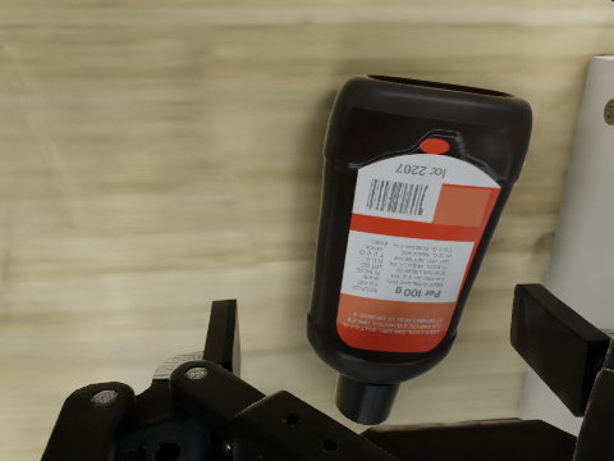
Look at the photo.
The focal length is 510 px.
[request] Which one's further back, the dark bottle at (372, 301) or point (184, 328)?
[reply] point (184, 328)
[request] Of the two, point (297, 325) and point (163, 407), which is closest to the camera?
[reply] point (163, 407)
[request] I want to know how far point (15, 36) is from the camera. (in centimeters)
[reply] 18.9
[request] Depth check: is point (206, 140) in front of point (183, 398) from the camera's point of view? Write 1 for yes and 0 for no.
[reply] 0
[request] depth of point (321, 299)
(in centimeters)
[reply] 22.1
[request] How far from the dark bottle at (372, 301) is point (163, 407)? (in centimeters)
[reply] 12.4
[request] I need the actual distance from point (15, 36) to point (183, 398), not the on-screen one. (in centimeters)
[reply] 16.2
